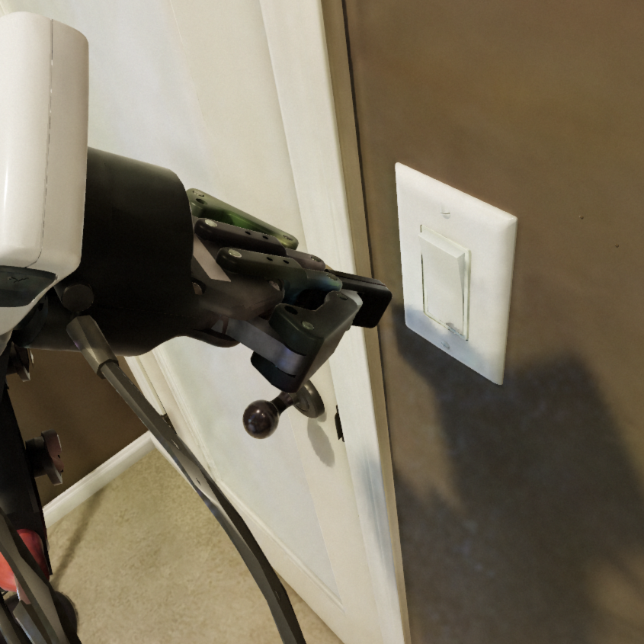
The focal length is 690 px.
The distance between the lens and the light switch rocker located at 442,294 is 38.0 cm.
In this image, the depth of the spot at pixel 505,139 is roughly 29.3 cm.
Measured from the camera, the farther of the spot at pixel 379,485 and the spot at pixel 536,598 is the spot at pixel 379,485.
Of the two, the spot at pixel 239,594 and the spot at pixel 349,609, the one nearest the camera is the spot at pixel 349,609.
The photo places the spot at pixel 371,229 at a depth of 41.0 cm.
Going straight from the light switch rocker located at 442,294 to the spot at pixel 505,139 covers 10.7 cm.
